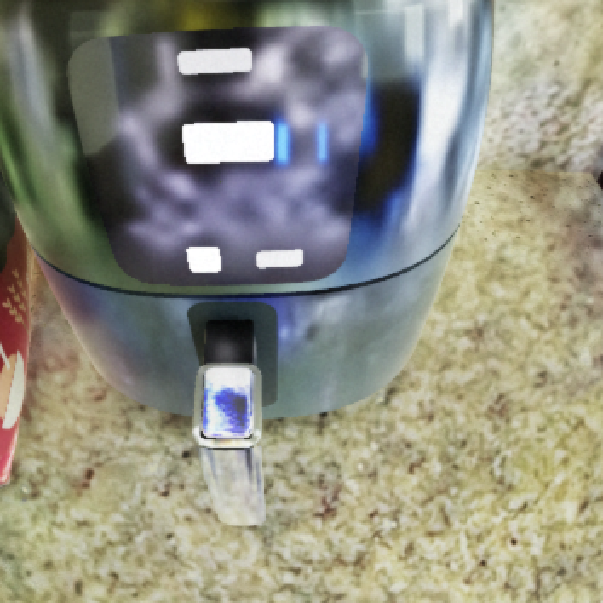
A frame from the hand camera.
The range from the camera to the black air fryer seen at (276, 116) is 17.4 cm.
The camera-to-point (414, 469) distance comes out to 37.1 cm.
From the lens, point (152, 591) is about 31.0 cm away.
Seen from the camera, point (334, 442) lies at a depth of 38.2 cm.
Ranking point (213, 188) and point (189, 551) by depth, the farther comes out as point (189, 551).
